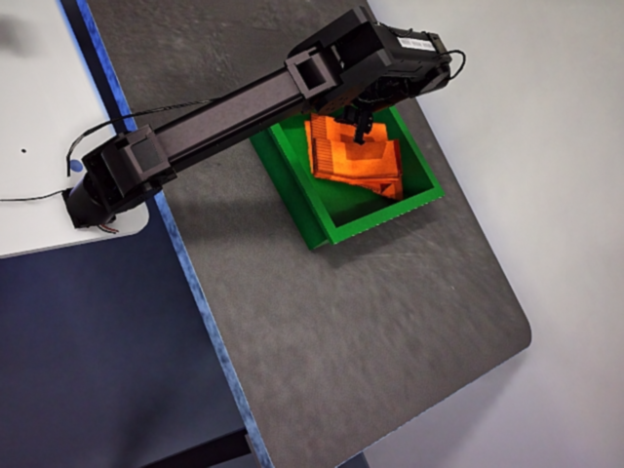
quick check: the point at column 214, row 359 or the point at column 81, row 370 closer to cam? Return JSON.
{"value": "point at column 81, row 370"}
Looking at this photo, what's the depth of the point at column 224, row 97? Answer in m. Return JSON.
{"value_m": 0.80}
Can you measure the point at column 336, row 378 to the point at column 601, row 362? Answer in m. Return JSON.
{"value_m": 0.64}
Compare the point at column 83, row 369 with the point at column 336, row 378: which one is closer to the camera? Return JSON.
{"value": "point at column 336, row 378"}
